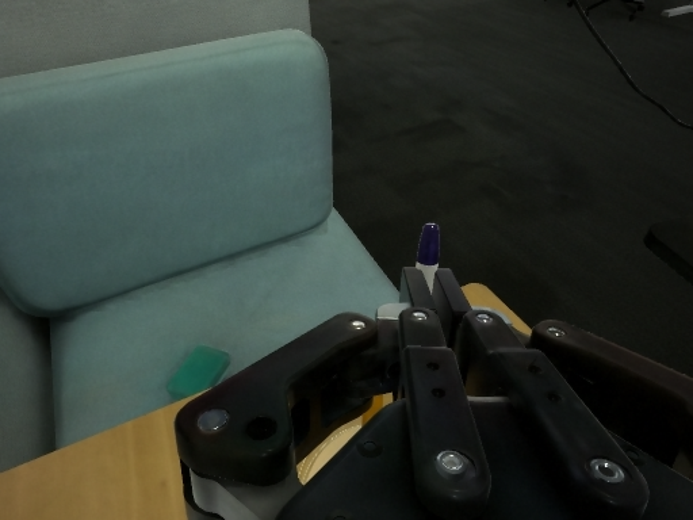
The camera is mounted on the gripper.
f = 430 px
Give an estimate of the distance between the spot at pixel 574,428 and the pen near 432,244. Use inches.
3.4 inches
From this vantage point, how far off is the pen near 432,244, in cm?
15.8 centimetres
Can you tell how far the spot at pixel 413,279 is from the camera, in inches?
6.1 inches
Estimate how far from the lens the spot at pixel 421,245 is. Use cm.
16.0 centimetres
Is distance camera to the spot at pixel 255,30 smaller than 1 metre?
yes
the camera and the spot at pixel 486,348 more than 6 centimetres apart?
yes
